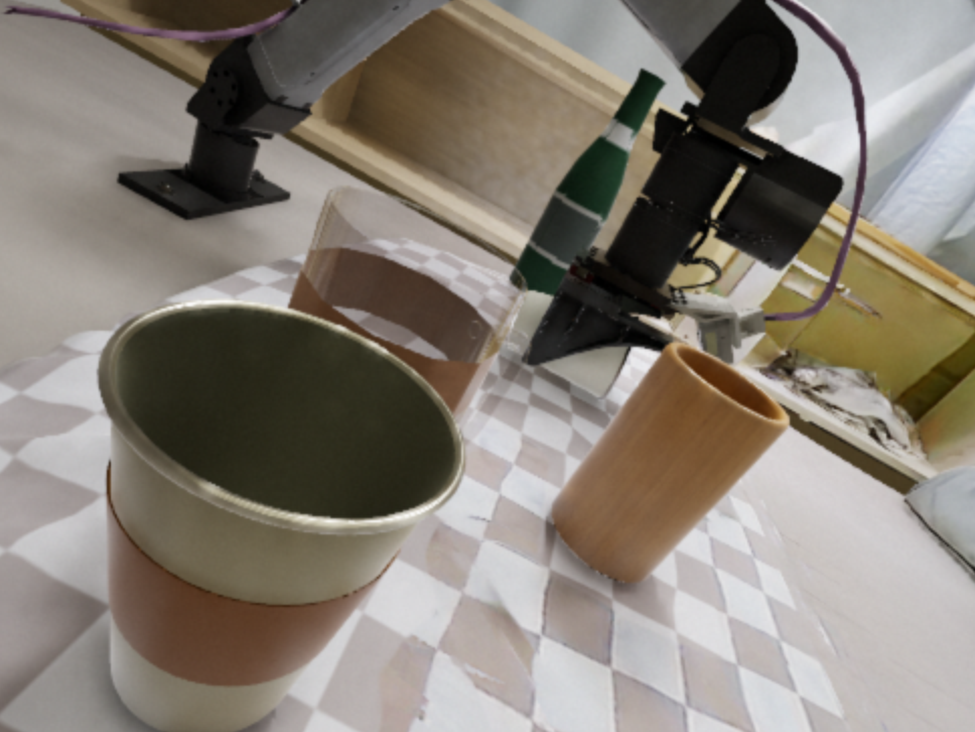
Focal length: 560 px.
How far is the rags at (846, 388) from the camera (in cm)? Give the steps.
Physical size ≈ 25.3 cm
Edge pixels: (786, 351), (904, 423)
Size in the image = sqrt((904 - 786)^2 + (423 - 351)^2) = 138 px
Depth = focal length * physical size / size in the image = 560 * 25.3 / 138 = 102.7 cm
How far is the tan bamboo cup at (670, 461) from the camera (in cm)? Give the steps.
Physical size ≈ 13.7 cm
Edge pixels: (590, 568), (738, 371)
Size in the image = sqrt((738 - 590)^2 + (568 - 371)^2) = 246 px
Depth = focal length * physical size / size in the image = 560 * 13.7 / 246 = 31.2 cm
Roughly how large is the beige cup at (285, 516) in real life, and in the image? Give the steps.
Physical size ≈ 10.6 cm
Edge pixels: (275, 304), (294, 683)
Size in the image = sqrt((294 - 275)^2 + (683 - 304)^2) = 379 px
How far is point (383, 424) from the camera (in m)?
0.172
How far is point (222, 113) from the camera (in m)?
0.548
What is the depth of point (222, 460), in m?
0.177
